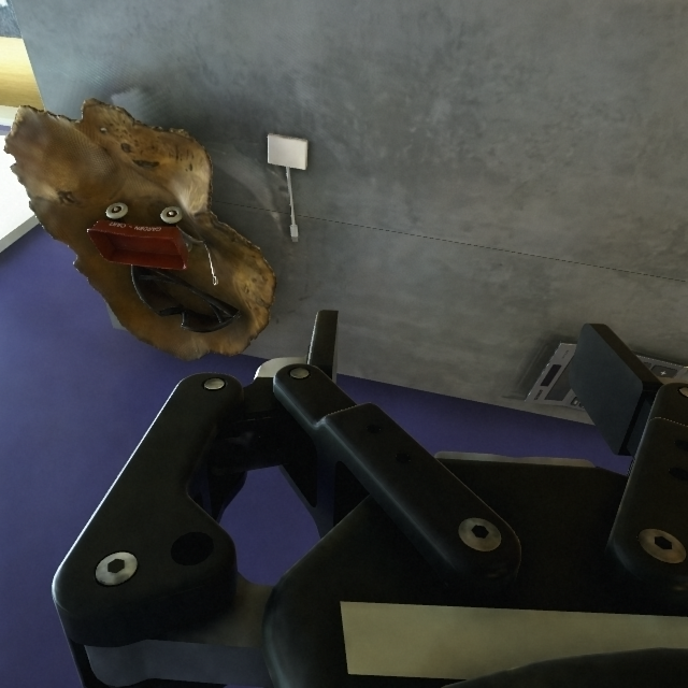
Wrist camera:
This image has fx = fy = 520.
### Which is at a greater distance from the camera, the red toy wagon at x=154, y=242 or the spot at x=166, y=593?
The red toy wagon at x=154, y=242.

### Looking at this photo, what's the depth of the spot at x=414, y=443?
90 mm.

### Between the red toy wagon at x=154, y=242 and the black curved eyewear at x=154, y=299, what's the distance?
80 mm.

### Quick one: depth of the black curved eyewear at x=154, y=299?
606 mm.

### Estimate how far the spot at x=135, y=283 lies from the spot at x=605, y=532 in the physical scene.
587 mm.

